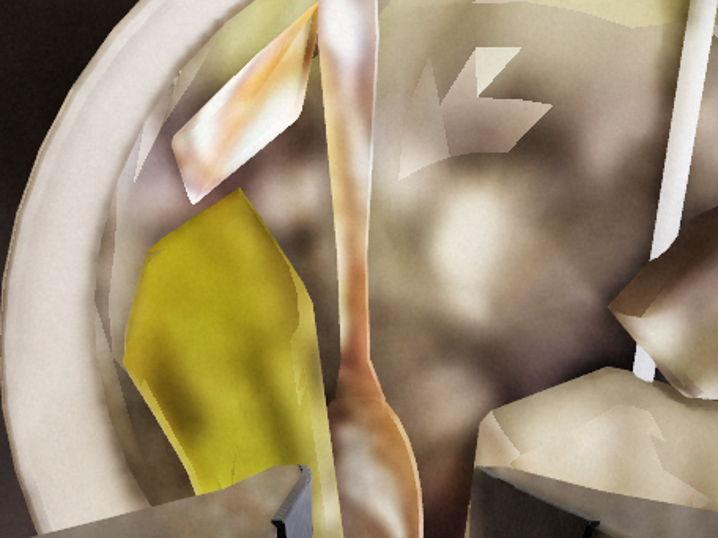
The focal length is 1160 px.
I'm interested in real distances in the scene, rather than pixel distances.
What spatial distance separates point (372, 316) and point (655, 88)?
0.083m

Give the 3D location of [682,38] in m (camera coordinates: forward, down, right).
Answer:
(0.264, -0.051, 0.072)

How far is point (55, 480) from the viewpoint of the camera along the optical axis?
249 millimetres

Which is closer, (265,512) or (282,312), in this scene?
(265,512)

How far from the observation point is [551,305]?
274mm

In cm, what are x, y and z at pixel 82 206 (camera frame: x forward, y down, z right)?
(25.5, -1.4, -6.1)

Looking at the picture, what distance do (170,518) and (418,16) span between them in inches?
7.23

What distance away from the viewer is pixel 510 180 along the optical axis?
27.1 cm

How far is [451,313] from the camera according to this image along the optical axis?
275 mm

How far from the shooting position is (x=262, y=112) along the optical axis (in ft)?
0.832

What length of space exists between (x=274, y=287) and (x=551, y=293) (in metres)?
0.065

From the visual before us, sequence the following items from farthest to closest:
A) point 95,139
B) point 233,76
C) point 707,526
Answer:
point 233,76 → point 95,139 → point 707,526

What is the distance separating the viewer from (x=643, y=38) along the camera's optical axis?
26.2cm

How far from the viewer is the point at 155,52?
242 millimetres

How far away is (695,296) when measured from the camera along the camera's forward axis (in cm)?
26.4

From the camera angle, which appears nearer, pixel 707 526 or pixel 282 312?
pixel 707 526

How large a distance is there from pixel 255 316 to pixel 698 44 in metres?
0.114
